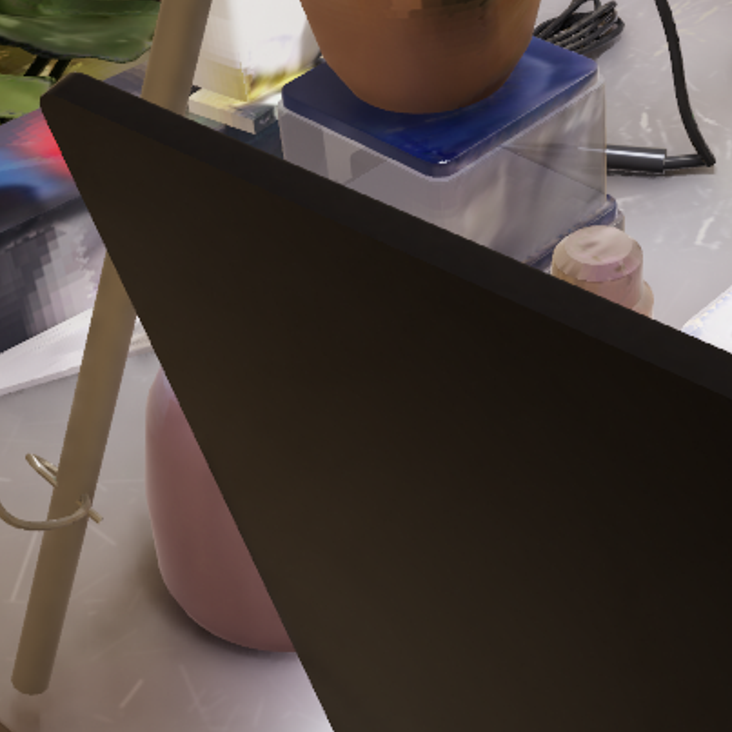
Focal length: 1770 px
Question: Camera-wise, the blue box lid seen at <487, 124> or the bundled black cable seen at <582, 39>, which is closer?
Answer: The blue box lid

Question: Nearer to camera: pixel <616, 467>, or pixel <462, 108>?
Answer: Pixel <616, 467>

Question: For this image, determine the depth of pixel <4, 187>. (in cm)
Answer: 62.9 cm

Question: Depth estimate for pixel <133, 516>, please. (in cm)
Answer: 56.2 cm

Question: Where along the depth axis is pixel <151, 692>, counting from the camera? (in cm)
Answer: 50.5 cm

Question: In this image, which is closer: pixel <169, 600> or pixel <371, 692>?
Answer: Pixel <371, 692>

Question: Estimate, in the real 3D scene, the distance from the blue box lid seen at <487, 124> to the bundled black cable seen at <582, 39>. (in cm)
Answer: 24.5 cm

